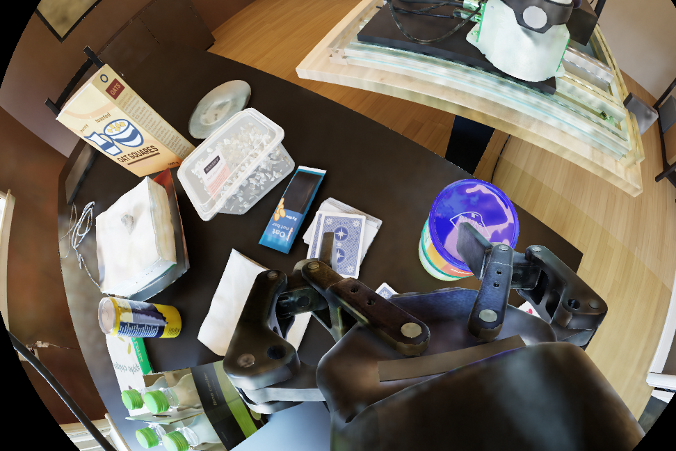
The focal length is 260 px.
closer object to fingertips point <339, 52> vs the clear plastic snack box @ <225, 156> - the clear plastic snack box @ <225, 156>
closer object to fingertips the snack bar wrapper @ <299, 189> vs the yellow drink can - the snack bar wrapper
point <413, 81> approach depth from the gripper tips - 29.9 centimetres
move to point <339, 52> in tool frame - 4.7 centimetres to the left; 20.5 centimetres up; 34.1 centimetres forward
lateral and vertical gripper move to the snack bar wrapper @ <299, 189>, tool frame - 10.5 centimetres to the left; 2.8 centimetres down
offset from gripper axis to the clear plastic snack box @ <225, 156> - 22.0 centimetres to the left; 2.8 centimetres up
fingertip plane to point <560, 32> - 13.1 centimetres
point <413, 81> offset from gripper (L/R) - 8.4 centimetres to the right
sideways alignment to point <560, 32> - 27.3 centimetres to the right
